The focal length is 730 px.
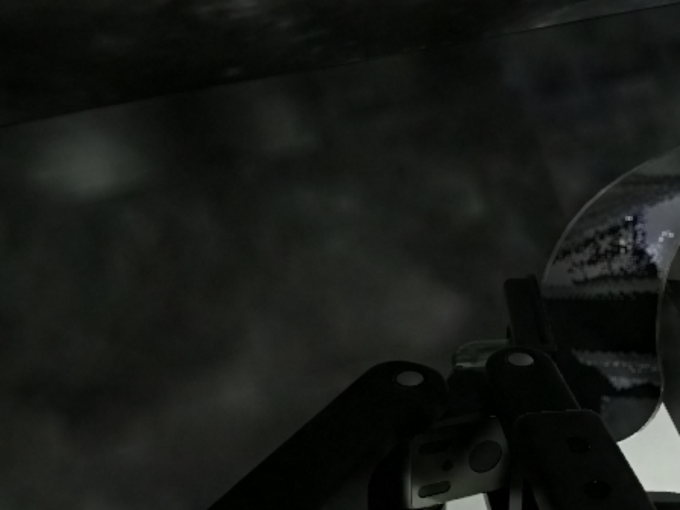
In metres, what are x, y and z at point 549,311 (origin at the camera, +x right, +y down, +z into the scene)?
(0.046, 0.012, 0.154)

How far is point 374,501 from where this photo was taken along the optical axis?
125mm

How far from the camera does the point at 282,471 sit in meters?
0.098

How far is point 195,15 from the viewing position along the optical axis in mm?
159

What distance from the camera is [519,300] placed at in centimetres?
14.8

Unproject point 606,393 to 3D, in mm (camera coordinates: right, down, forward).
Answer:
(57, 30, 149)

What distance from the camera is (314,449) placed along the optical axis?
102 mm

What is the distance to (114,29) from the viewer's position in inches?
6.22

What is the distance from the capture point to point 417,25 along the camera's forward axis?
7.25 inches

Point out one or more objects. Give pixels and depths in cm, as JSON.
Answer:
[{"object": "faucet handle", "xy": [603, 282], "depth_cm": 15.1}]

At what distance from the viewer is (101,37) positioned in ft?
0.524
